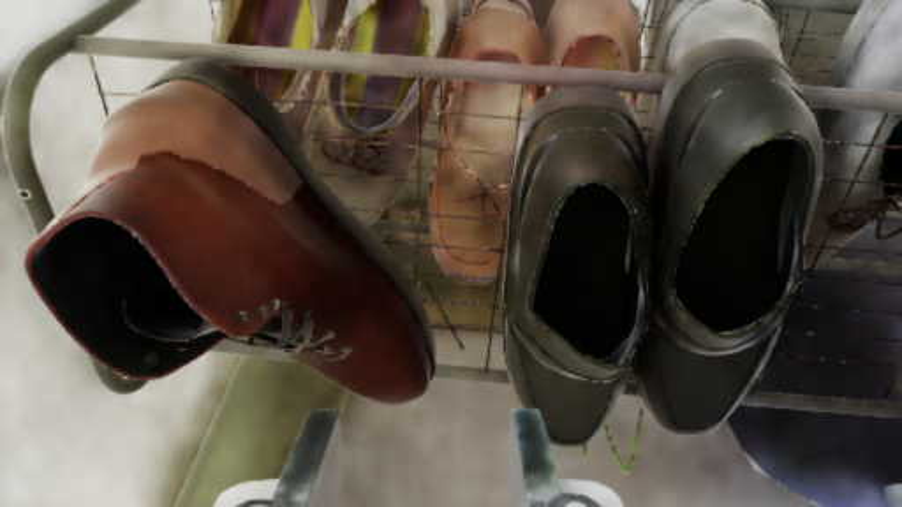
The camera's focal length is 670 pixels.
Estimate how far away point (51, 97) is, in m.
0.449
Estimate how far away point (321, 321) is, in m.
0.437
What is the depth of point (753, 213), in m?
0.431
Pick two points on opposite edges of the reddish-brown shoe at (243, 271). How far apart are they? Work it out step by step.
Physical size ≈ 17.6 cm
Edges: (118, 372), (337, 197)
Size in pixels = sqrt((337 - 118)^2 + (372 - 197)^2) = 280 px
